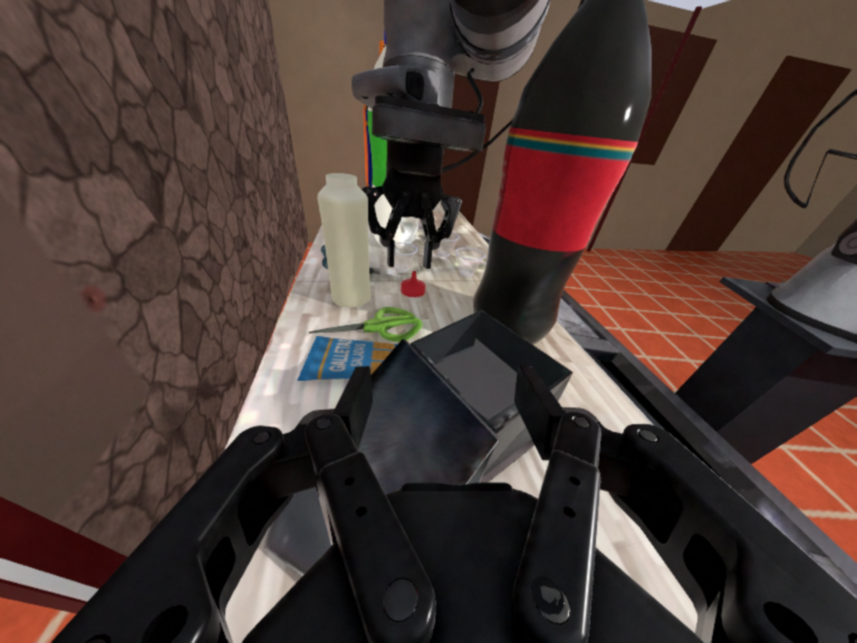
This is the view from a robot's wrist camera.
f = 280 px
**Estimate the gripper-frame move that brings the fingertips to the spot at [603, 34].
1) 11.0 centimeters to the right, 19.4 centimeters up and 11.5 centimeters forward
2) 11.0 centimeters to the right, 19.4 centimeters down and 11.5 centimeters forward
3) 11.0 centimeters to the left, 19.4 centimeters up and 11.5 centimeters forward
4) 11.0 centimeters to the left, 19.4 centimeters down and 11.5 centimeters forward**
1

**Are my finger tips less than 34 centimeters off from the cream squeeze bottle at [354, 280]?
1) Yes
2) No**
1

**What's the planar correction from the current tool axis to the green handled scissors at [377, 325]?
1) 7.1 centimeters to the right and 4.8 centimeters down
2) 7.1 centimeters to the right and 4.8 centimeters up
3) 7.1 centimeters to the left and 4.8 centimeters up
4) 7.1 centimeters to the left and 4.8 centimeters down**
4

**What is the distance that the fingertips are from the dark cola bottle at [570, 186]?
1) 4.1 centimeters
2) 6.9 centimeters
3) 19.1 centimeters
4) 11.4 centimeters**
3

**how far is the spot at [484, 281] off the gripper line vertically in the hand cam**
0.7 centimeters up

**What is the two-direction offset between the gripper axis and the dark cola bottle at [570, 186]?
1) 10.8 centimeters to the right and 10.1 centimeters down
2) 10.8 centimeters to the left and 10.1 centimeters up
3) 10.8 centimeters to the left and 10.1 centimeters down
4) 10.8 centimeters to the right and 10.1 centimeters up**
4

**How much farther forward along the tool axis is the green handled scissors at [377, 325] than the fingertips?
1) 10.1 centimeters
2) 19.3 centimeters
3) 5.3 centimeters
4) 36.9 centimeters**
2

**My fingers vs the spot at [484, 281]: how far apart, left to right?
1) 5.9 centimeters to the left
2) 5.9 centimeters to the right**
2

